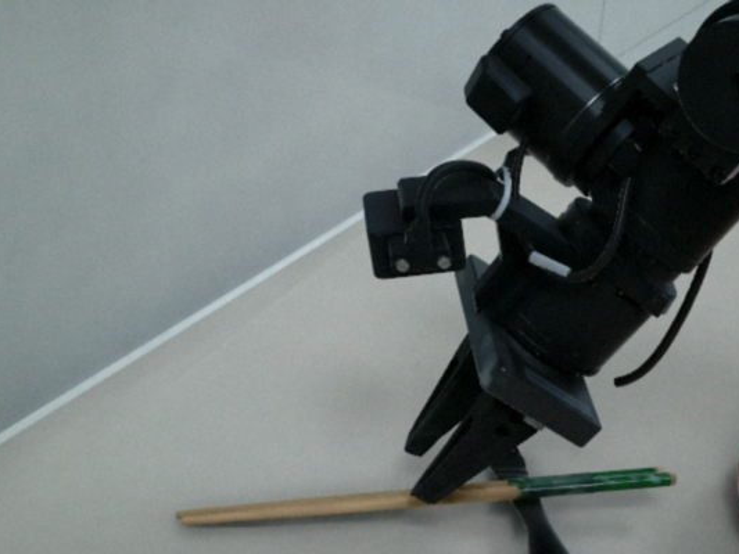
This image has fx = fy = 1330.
Q1. What's the camera depth reading for the wooden chopsticks at pixel <397, 497>? Roughly is fine. Reply in plain English.
A1. The wooden chopsticks at pixel <397, 497> is at a depth of 25 inches.

Q2. Tell me the distance from the viewpoint to the black spoon at pixel <540, 538>. Roughly is fine. Reply in plain English.
A2. The distance from the camera to the black spoon at pixel <540, 538> is 23 inches.

Q3. the depth at pixel <533, 64>? Roughly is fine. Reply in plain English.
A3. The z-distance from the camera to pixel <533, 64> is 22 inches.

